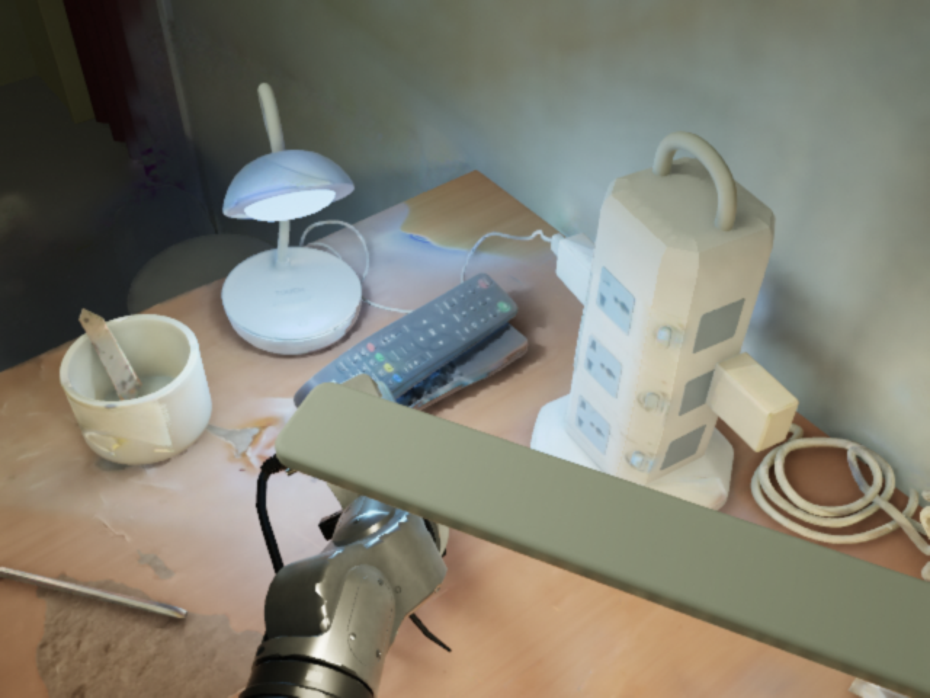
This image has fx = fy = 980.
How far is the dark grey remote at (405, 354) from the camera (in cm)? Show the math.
Actual size ≈ 5.4 cm
Opposite edges: (386, 325), (422, 380)
Apparent size = √((422 − 386)² + (380 − 325)²) = 66 px
Depth = focal length × actual size / apparent size = 980 × 5.4 / 66 = 80.2 cm
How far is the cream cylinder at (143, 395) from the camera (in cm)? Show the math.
Actual size ≈ 11.9 cm
Opposite edges: (110, 320), (170, 458)
Apparent size = √((170 − 110)² + (458 − 320)²) = 150 px
Depth = focal length × actual size / apparent size = 980 × 11.9 / 150 = 77.7 cm
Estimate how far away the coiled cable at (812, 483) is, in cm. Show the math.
Actual size ≈ 11.7 cm
Opposite edges: (757, 468), (913, 512)
Apparent size = √((913 − 757)² + (512 − 468)²) = 162 px
Depth = focal length × actual size / apparent size = 980 × 11.7 / 162 = 70.8 cm
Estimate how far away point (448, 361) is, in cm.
80.6
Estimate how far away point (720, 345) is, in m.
0.627
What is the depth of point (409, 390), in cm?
79.8
